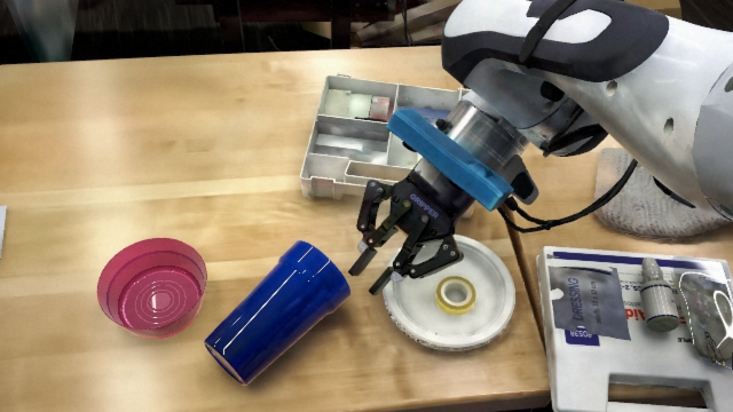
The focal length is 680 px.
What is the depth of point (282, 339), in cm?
71.0
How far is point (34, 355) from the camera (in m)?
0.74
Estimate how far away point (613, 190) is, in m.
0.68
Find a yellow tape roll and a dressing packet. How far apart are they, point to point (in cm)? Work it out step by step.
Yellow tape roll: pixel (452, 280), depth ≈ 79.4 cm
Dressing packet: pixel (603, 308), depth ≈ 77.4 cm
Gap in the image plane ≈ 17.1 cm
Depth gap = 79.4 - 77.4 = 2.0 cm
Distance = sqrt(gap in the image plane^2 + depth gap^2) = sqrt(17.1^2 + 2.0^2) = 17.2 cm
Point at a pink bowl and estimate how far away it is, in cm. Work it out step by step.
Position in the image: (138, 291)
Edges: (97, 288), (205, 288)
Size in pixels = 205 - 97 = 108 px
Actual size ≈ 11.7 cm
Depth = focal length * actual size / size in pixels = 680 * 11.7 / 108 = 73.7 cm
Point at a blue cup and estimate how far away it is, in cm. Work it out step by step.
Position in the image: (313, 283)
Edges: (223, 368), (330, 261)
Size in pixels = sqrt((330 - 223)^2 + (368 - 261)^2) = 151 px
Actual size ≈ 16.1 cm
Depth = focal length * actual size / size in pixels = 680 * 16.1 / 151 = 72.5 cm
